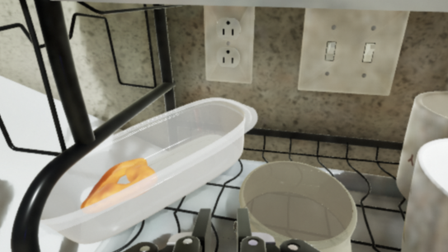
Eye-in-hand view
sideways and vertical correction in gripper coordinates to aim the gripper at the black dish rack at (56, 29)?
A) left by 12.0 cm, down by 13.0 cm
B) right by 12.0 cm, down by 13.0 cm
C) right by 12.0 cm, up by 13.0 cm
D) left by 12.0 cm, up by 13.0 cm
D
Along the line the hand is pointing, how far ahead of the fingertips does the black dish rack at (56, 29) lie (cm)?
1.5 cm.
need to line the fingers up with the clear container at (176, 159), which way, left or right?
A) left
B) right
A
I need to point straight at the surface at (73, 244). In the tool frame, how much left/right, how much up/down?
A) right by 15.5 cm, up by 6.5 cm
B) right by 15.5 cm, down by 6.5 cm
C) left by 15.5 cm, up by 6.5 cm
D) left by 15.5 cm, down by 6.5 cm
D
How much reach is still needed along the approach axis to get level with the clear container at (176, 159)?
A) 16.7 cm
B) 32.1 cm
A
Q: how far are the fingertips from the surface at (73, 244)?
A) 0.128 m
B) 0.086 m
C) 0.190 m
C
